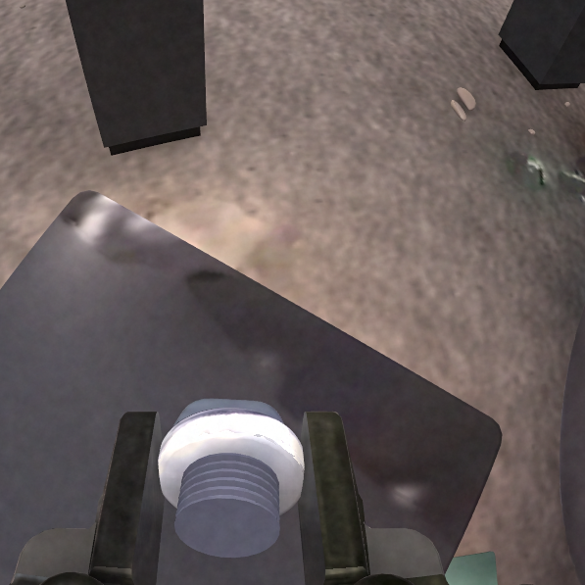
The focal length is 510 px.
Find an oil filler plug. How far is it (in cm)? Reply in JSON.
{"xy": [202, 472], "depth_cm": 8.9}
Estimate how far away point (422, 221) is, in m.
0.505
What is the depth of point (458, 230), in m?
0.502
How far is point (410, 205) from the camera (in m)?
0.514
